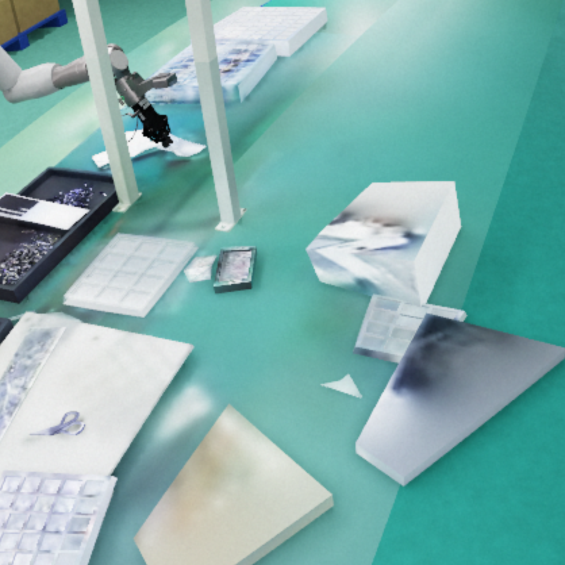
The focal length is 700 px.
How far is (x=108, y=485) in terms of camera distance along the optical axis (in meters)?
1.026

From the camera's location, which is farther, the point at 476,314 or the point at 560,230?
the point at 560,230

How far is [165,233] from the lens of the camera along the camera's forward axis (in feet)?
5.242

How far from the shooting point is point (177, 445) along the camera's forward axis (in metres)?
1.116

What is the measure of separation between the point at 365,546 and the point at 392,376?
0.312m

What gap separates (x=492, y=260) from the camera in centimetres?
139.8

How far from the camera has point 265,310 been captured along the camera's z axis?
4.426ft

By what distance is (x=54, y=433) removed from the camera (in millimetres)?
1137

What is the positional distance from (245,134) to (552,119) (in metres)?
0.877

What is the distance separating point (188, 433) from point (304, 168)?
84.8 cm

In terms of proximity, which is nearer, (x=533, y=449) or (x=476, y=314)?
(x=533, y=449)

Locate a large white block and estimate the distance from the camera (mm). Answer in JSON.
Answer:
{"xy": [414, 219], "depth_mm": 1333}

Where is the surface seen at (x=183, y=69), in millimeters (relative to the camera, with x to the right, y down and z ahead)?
(-341, -713, 2253)

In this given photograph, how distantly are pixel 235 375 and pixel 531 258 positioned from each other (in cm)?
66.1

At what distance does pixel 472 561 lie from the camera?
2.914ft

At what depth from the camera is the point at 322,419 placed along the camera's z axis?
112.3 centimetres

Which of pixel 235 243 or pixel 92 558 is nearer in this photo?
pixel 92 558

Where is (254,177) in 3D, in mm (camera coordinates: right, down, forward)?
(-72, -264, 1744)
